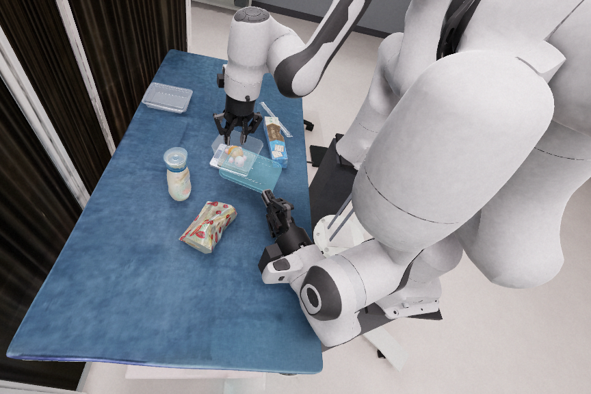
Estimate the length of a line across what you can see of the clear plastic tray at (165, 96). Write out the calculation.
True size: about 15.2 cm
Edges: (145, 93), (189, 102)
Size in pixels = sqrt((189 - 145)^2 + (102 - 93)^2) = 45 px
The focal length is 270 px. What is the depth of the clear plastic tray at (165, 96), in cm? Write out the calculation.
Distance = focal length * true size / size in pixels = 270 * 15.2 / 45 = 91.2 cm
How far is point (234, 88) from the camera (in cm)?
63.2
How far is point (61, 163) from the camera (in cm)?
73.2
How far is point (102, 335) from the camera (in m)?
0.531
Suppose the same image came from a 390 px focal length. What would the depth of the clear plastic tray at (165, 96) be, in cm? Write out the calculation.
Distance = focal length * true size / size in pixels = 390 * 15.2 / 45 = 131.7 cm
